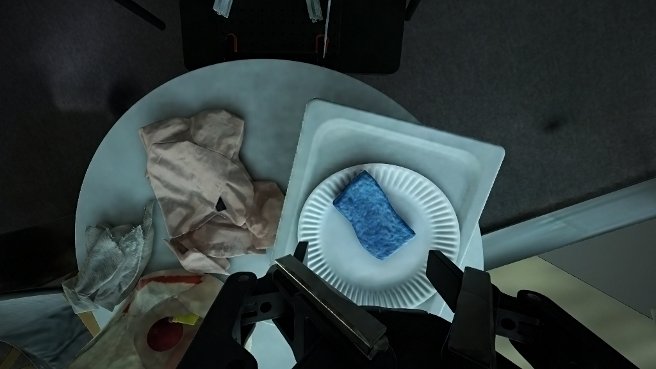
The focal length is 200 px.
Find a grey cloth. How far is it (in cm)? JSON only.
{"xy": [109, 286], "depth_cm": 46.9}
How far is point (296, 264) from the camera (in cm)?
9.6
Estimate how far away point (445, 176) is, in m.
0.276
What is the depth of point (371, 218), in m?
0.273
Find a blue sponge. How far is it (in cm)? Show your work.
Position in the image: (370, 200)
Opposite edges: (347, 184), (397, 250)
Size in the image = √((397 − 347)² + (250 − 184)²) = 83 px
Actual size ≈ 11.3 cm
Distance = focal length × actual size ÷ size in the image = 200 × 11.3 ÷ 83 = 27.2 cm
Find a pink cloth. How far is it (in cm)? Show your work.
Position in the image: (197, 199)
Opposite edges: (194, 116), (234, 256)
Size in the image = √((234 − 194)² + (256 − 116)²) = 146 px
Actual size ≈ 30.6 cm
Distance = focal length × actual size ÷ size in the image = 200 × 30.6 ÷ 146 = 41.9 cm
